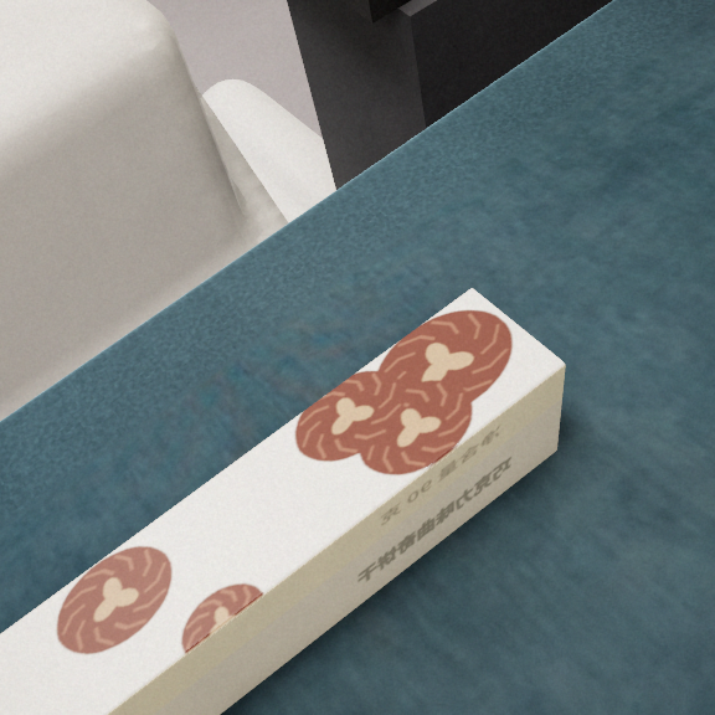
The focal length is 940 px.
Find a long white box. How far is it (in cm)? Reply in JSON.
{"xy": [359, 502], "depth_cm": 25.4}
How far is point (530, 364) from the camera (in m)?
0.267
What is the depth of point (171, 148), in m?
0.497
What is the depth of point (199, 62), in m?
1.676
